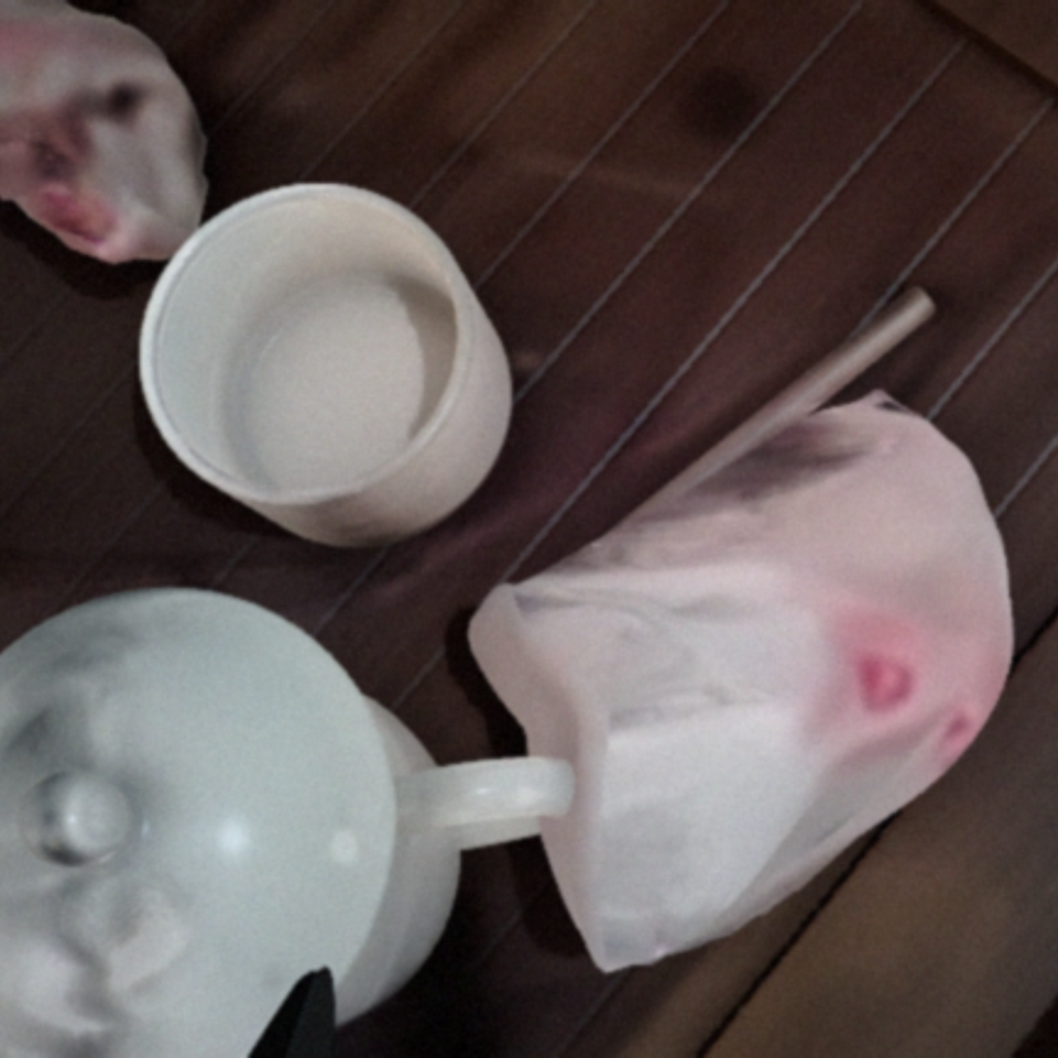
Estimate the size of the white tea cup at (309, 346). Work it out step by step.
Physical size: about 8.8 cm
Opposite edges: (174, 257), (492, 468)
Apparent size = sqrt((492 - 174)^2 + (468 - 257)^2) = 382 px
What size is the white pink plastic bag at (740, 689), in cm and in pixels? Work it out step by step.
Physical size: about 10.9 cm
Opposite edges: (575, 781), (1001, 545)
Apparent size = sqrt((1001 - 575)^2 + (781 - 545)^2) = 487 px
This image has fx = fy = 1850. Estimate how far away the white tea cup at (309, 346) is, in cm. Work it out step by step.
Distance = focal length * physical size / apparent size = 1850 * 8.8 / 382 = 42.6 cm
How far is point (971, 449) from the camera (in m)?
0.458
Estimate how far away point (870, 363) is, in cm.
46.0
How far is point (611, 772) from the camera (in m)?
0.368
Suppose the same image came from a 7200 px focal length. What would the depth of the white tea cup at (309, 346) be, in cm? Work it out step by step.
Distance = focal length * physical size / apparent size = 7200 * 8.8 / 382 = 165.9 cm
